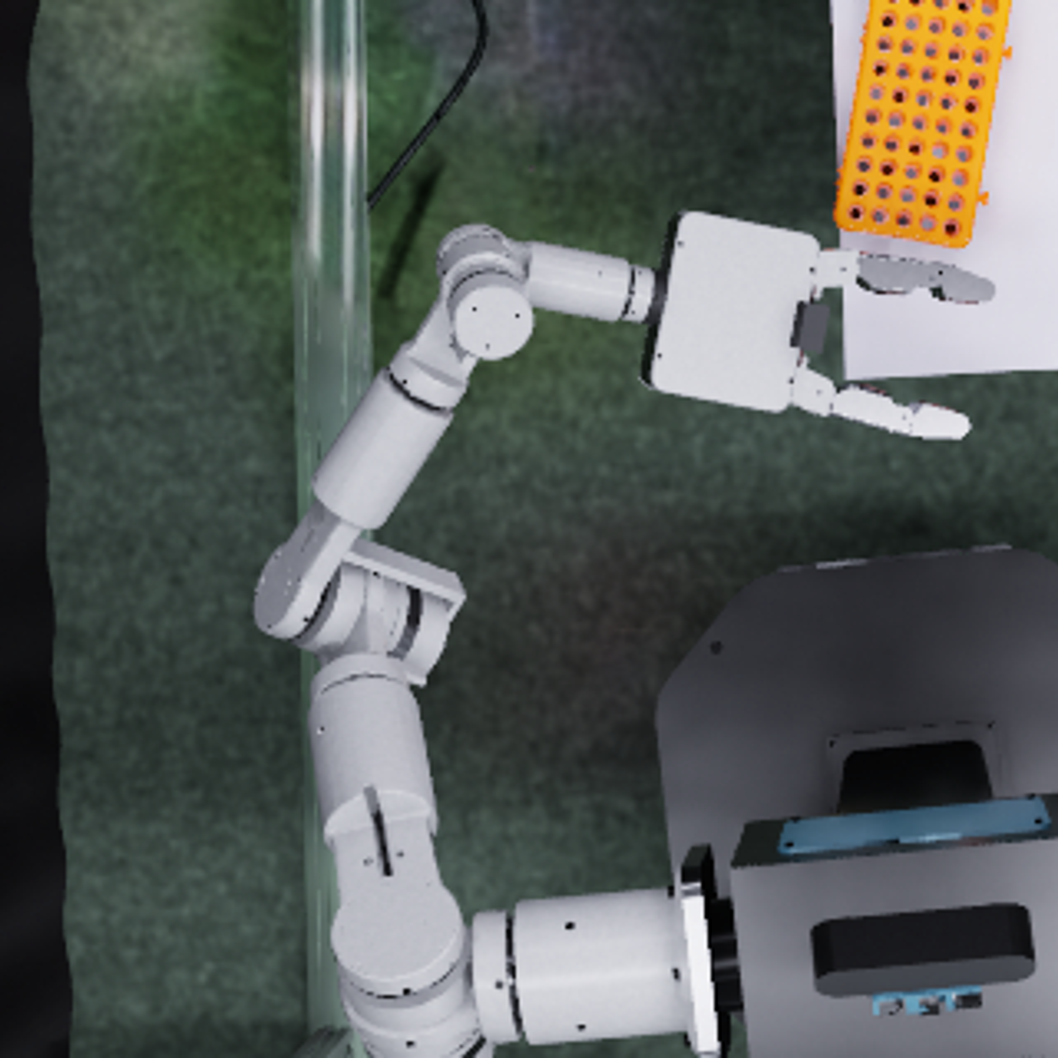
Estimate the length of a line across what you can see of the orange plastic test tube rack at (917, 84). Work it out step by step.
True span ≈ 12.6 cm
Edges: (853, 104), (991, 126)
Span in the image = √((991 - 853)² + (126 - 104)²) = 140 px
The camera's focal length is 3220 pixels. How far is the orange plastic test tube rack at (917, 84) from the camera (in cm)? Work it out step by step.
Distance = focal length × true span / span in the image = 3220 × 12.6 / 140 = 289.8 cm
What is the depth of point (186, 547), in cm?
365.6
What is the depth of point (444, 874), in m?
3.638
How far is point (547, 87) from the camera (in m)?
3.592
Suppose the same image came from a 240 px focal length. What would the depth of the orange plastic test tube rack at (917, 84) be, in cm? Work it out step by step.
Distance = focal length × true span / span in the image = 240 × 12.6 / 140 = 21.6 cm
